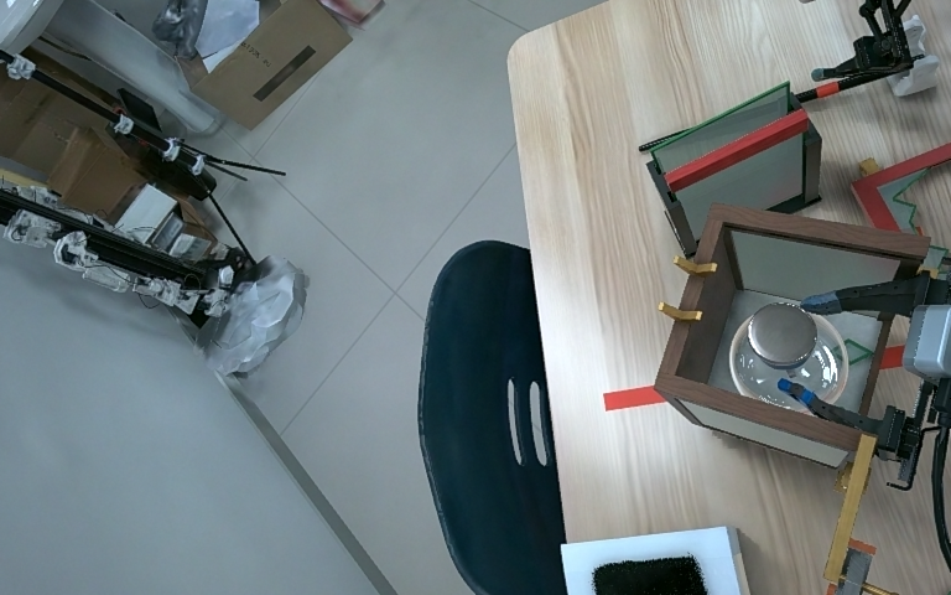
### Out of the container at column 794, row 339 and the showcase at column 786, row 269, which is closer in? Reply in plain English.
Comparing how far the container at column 794, row 339 and the showcase at column 786, row 269 are from the camera, the nearer is the container.

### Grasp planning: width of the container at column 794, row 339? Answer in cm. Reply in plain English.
The container at column 794, row 339 has a width of 4.8 centimetres.

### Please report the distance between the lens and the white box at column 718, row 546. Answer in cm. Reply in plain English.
The camera is separated from the white box at column 718, row 546 by 58.1 centimetres.

